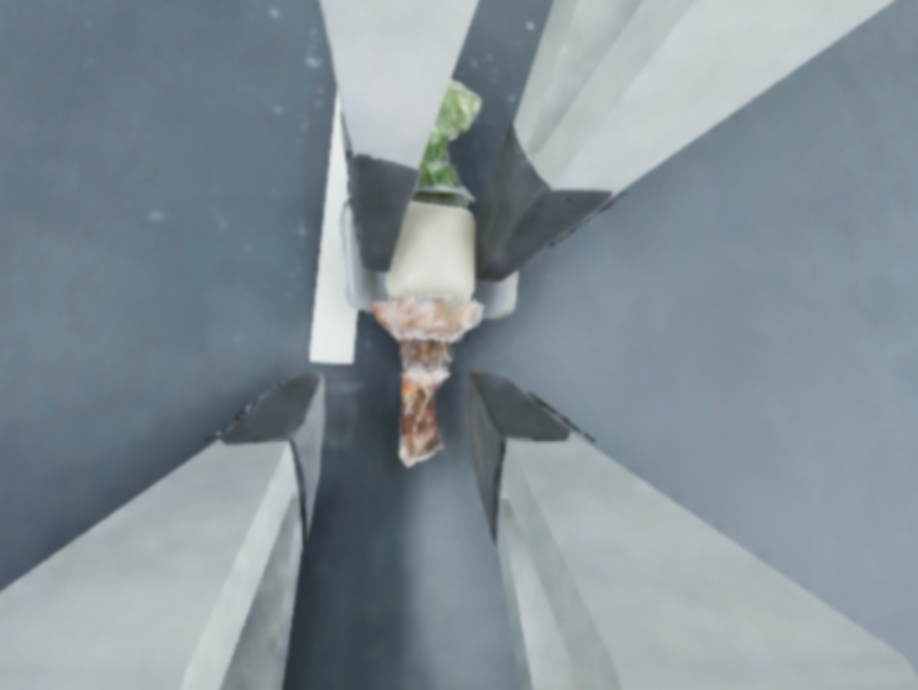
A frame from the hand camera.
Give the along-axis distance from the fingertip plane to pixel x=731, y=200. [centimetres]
7.4 centimetres from the fingertips.
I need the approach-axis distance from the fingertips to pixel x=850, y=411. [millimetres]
39 millimetres.
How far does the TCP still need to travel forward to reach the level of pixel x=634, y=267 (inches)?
Approx. 2.1 inches.
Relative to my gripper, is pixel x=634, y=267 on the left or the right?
Right for pixel x=634, y=267.
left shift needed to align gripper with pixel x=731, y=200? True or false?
False.
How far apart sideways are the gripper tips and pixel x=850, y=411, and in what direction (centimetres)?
Probably 10.4 centimetres to the right.
